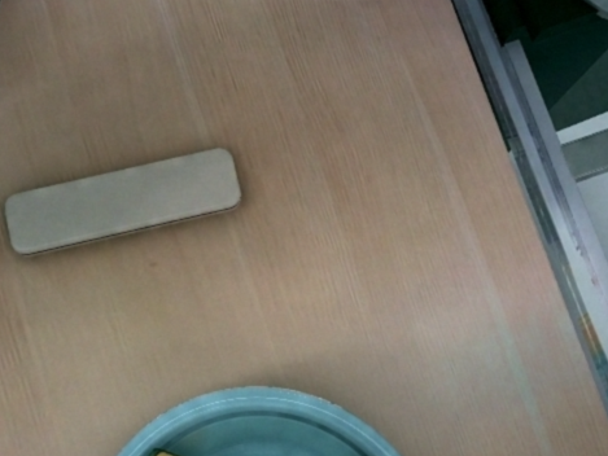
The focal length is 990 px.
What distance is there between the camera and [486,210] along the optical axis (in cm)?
74.6

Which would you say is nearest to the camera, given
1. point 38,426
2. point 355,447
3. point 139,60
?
point 355,447

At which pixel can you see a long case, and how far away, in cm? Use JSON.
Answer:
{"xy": [61, 218], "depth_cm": 71.3}

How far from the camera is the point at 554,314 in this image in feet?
2.409

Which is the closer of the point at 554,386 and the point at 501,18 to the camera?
the point at 554,386

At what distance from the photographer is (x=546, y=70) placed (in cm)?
94.8

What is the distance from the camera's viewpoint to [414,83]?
76.2cm

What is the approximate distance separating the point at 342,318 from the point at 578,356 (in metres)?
0.173

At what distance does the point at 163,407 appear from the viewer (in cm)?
71.1

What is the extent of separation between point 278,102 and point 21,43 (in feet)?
0.668

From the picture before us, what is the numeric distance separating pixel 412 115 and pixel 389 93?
2.5 cm

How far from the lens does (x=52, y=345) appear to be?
0.715 m

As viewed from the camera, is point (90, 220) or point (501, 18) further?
point (501, 18)

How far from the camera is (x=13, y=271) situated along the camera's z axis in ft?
2.375

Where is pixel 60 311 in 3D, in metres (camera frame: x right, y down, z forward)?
(-0.179, 0.061, 0.720)

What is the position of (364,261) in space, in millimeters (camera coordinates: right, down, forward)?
(45, 24, 736)

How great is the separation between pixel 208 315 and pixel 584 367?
276 mm

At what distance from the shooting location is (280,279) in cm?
73.1
